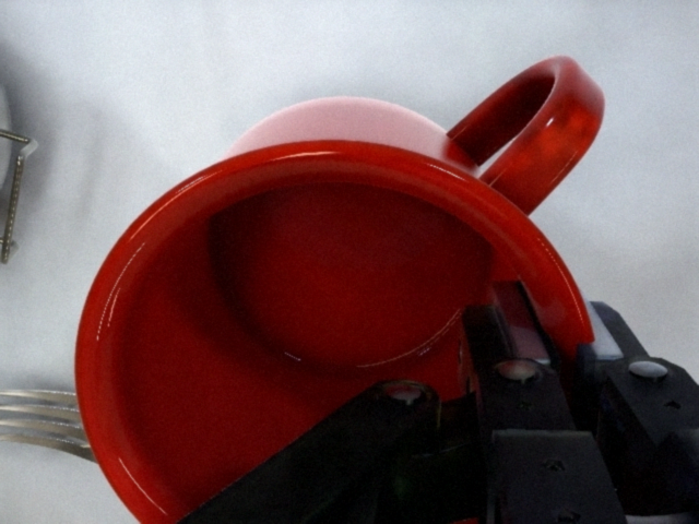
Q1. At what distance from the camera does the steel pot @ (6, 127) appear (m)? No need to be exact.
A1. 0.24 m

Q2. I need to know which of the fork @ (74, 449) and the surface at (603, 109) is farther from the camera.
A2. The fork @ (74, 449)

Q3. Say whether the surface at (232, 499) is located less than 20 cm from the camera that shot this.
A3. Yep

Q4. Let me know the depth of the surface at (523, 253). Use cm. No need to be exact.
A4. 13 cm

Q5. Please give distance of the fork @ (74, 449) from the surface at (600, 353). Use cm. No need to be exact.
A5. 21 cm

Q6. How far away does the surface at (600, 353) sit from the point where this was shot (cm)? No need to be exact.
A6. 13 cm

